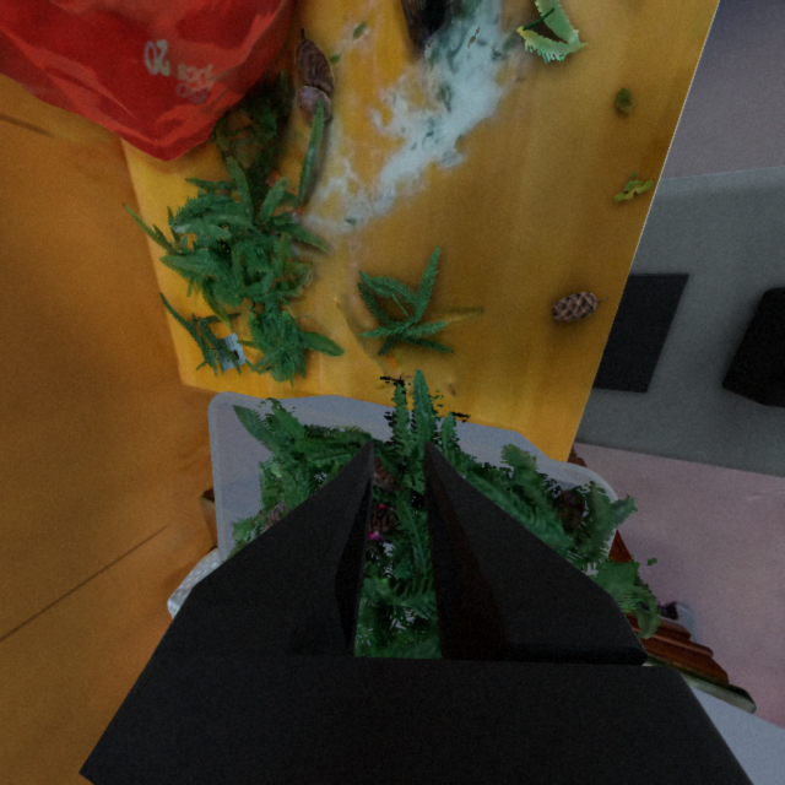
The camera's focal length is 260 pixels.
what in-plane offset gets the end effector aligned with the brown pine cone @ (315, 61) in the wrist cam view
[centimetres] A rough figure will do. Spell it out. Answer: left: seven centimetres and up: twenty-one centimetres
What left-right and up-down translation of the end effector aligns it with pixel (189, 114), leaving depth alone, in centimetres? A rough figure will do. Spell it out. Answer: left: twenty centimetres and up: nineteen centimetres
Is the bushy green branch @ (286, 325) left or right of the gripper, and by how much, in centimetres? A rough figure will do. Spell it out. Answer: left: fourteen centimetres
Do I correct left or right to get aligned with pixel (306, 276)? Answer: left
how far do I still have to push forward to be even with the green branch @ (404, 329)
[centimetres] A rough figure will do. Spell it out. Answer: nineteen centimetres
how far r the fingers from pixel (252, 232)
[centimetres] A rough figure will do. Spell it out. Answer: thirty-one centimetres
